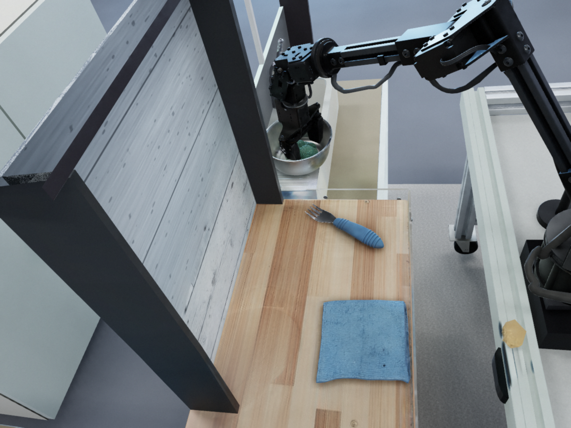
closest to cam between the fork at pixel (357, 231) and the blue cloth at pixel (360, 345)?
The blue cloth
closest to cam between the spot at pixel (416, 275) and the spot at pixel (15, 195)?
The spot at pixel (15, 195)
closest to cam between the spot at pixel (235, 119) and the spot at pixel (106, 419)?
The spot at pixel (235, 119)
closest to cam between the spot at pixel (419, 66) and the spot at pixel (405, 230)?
The spot at pixel (419, 66)
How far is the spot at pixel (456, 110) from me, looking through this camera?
1618 millimeters
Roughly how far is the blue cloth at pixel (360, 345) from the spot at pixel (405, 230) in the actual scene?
198 millimeters
